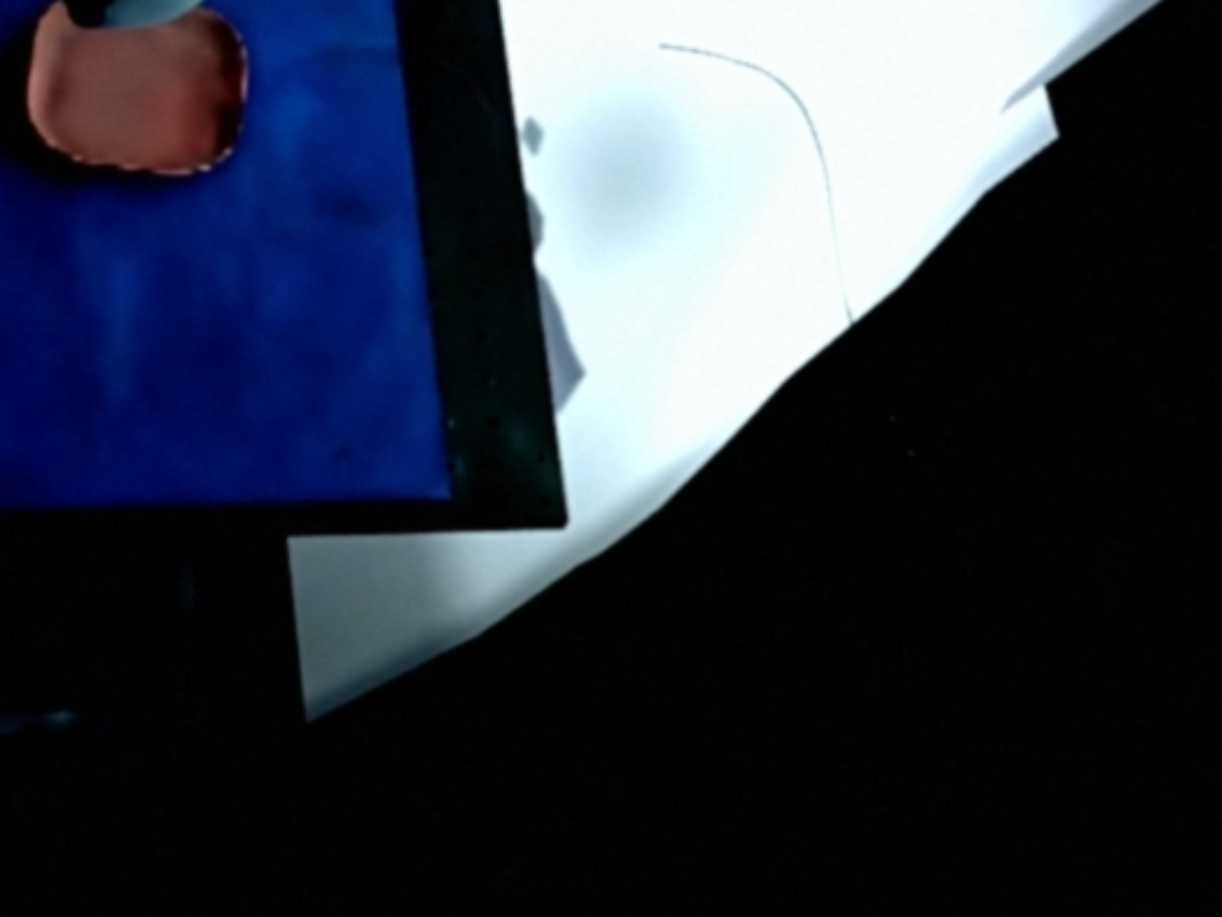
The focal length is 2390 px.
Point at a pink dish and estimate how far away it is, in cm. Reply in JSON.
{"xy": [105, 100], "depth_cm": 152.2}
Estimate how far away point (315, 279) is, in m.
1.50
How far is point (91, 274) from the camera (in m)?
1.47
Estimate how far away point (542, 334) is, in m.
1.53
